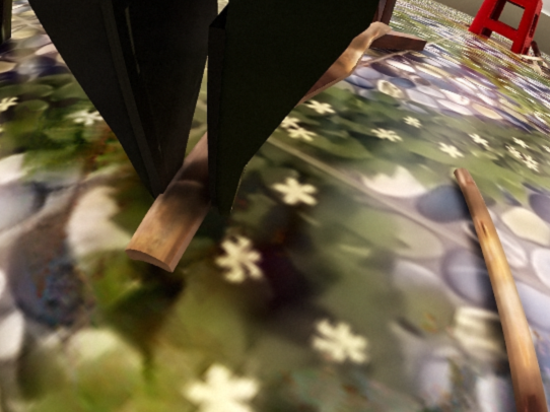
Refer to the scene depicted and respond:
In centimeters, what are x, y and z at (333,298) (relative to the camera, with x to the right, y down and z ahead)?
(2.3, 3.8, 14.2)

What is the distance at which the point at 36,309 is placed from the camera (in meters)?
0.11

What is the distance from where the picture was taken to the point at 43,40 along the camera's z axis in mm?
323

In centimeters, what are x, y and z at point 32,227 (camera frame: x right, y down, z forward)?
(-11.1, 1.0, 14.0)

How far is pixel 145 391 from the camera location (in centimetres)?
10.1

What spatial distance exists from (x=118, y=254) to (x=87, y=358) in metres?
0.05

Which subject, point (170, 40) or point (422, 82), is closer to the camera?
point (170, 40)

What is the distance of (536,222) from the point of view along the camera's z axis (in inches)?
8.50

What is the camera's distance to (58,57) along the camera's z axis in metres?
0.29

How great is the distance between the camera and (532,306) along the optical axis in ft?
0.50

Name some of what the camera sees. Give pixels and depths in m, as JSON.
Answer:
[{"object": "red plastic stool", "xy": [482, 18], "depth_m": 1.271}, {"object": "bent firewood strip", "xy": [184, 196], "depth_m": 0.100}]

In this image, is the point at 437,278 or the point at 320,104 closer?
the point at 437,278

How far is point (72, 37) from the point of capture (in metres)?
0.06

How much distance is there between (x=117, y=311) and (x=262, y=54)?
0.350ft

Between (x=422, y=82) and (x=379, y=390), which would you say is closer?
(x=379, y=390)

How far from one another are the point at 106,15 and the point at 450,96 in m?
0.44

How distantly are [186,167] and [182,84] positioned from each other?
0.03 m

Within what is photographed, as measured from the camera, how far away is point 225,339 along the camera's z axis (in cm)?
12.1
